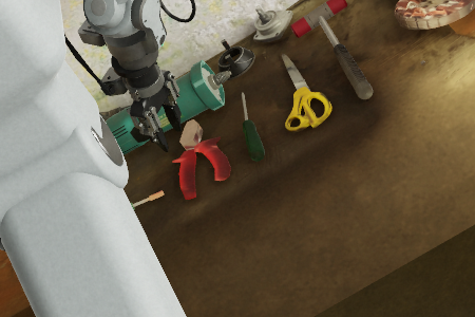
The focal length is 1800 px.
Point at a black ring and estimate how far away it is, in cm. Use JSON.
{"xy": [248, 57], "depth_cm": 300.7}
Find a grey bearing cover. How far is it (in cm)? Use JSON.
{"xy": [274, 24], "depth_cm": 301.5}
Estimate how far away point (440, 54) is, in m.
2.76
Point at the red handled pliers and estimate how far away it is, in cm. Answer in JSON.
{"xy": [207, 146], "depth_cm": 287.1}
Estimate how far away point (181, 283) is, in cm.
269.0
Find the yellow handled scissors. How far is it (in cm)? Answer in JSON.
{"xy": [299, 80], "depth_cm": 289.0}
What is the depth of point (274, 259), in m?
2.67
